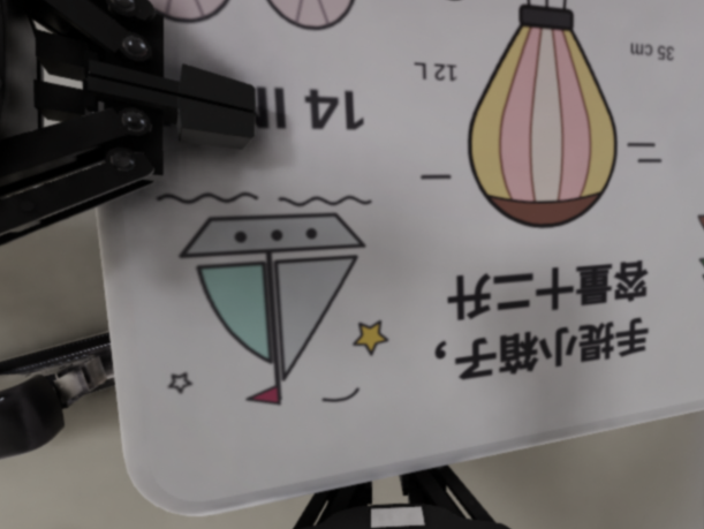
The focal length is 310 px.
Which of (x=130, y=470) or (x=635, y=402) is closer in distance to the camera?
(x=130, y=470)

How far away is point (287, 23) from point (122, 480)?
0.944 ft

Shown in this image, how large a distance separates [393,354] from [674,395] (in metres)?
0.148

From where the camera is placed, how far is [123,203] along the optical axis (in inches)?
4.03

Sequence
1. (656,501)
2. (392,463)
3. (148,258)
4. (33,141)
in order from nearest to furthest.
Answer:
(33,141) < (148,258) < (392,463) < (656,501)

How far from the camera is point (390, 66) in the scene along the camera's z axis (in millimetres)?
108

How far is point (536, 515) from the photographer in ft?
0.929

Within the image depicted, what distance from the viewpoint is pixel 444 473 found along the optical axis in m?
0.145

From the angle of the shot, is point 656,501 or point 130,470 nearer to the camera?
point 130,470

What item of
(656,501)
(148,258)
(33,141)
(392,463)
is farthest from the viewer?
(656,501)

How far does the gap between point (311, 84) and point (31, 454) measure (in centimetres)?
28.3

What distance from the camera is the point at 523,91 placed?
0.117 metres

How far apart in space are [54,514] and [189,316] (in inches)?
8.96

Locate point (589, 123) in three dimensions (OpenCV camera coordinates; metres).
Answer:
(0.102, -0.060, 0.123)

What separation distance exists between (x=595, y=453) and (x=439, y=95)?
354 mm

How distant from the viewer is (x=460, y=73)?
0.112m

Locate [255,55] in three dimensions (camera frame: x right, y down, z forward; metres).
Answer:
(-0.032, -0.070, 0.102)

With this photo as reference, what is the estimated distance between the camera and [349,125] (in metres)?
0.109

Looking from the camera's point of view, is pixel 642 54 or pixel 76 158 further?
pixel 642 54

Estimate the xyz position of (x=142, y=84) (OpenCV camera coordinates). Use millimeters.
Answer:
(-52, -45, 79)

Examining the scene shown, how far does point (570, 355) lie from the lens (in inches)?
5.31

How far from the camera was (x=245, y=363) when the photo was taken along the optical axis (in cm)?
11.4
